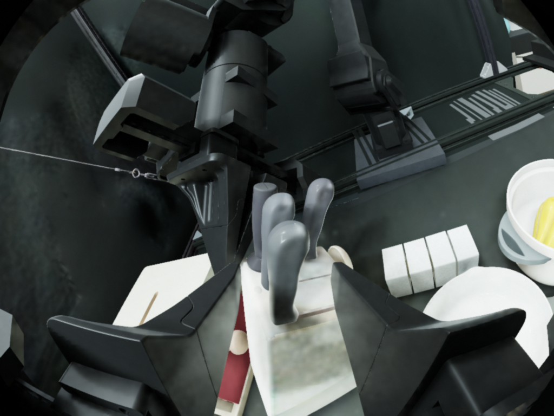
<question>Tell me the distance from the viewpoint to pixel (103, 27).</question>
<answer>399 mm.</answer>
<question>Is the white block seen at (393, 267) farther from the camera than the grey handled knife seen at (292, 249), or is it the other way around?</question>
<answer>The white block.</answer>
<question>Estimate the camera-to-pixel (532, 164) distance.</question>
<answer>164 mm.</answer>
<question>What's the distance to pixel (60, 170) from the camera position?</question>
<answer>308 mm.</answer>
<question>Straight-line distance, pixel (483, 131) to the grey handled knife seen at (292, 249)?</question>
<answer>405 mm.</answer>
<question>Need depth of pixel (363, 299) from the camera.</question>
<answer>75 mm.</answer>
